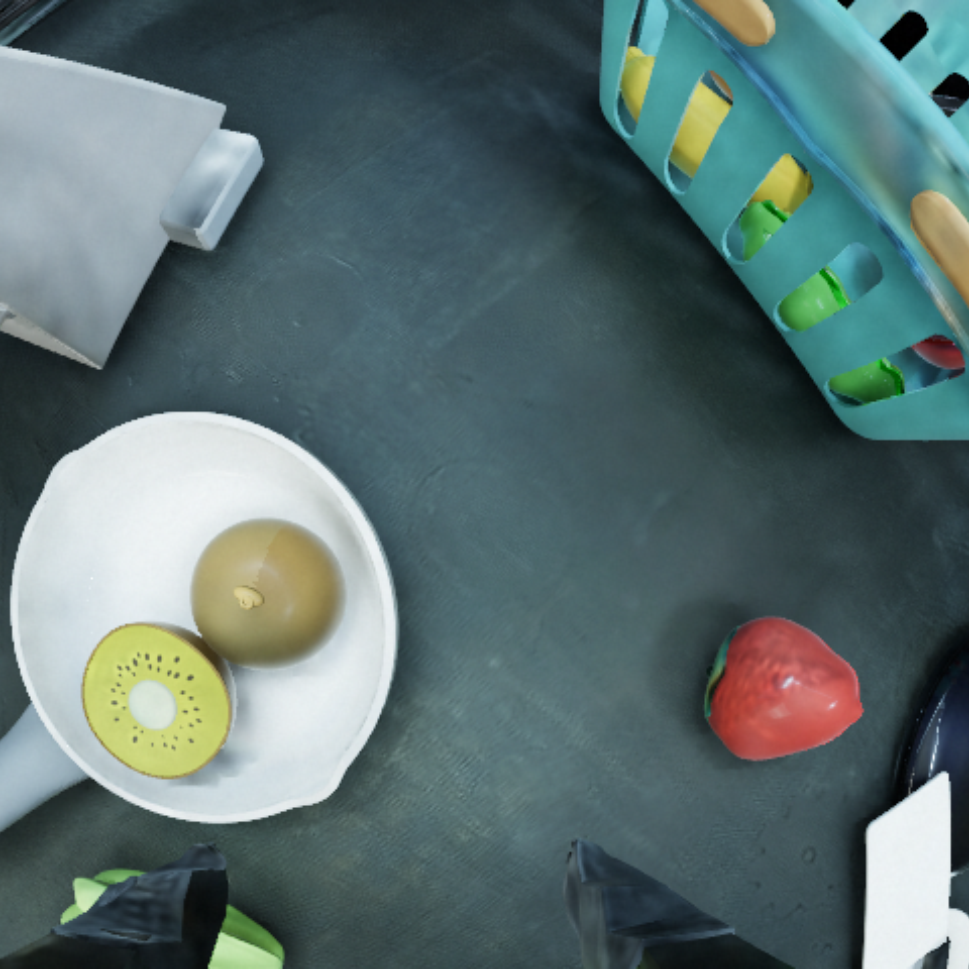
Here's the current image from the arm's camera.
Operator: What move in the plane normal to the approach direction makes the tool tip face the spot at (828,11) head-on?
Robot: Right: 8.9 centimetres, up: 15.2 centimetres.
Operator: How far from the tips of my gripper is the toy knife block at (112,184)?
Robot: About 18.7 centimetres.
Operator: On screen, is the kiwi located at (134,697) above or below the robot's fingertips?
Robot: Above.
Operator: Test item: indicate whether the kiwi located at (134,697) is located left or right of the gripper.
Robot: Left.
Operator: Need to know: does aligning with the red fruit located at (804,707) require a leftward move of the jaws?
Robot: No.
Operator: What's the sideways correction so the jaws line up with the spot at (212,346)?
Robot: Left: 6.6 centimetres.
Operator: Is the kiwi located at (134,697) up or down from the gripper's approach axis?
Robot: Down.
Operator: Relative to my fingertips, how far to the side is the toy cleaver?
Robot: Right: 21.0 centimetres.
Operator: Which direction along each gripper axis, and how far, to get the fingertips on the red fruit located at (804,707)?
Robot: Right: 11.2 centimetres, down: 1.9 centimetres, forward: 5.2 centimetres.
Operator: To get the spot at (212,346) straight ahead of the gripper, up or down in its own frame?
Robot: Up.
